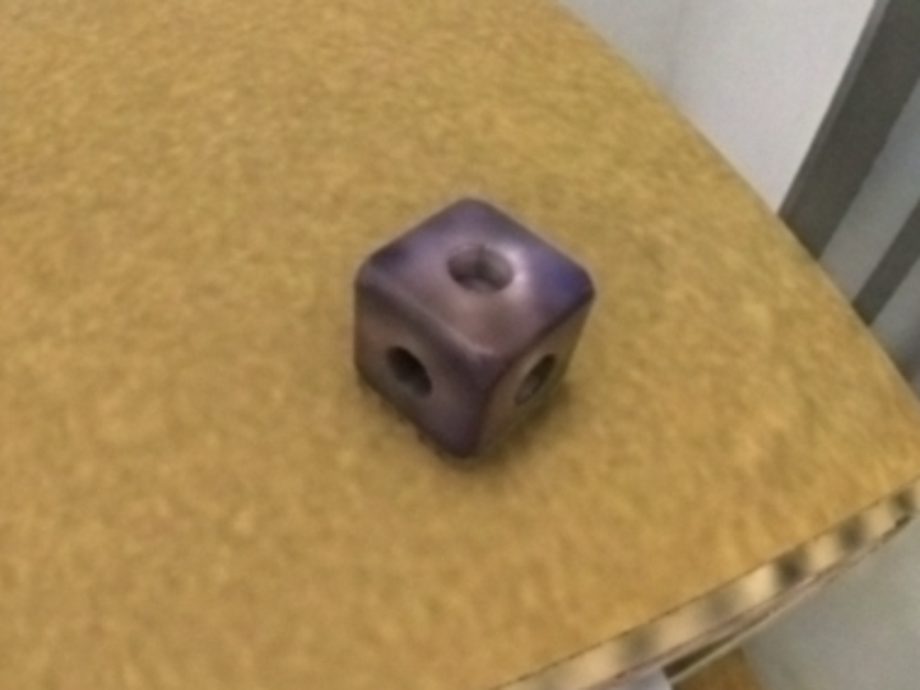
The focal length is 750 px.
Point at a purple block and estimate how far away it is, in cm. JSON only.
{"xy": [474, 320], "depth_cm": 12.4}
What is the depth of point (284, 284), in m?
0.174
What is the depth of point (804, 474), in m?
0.149
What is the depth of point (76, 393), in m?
0.159
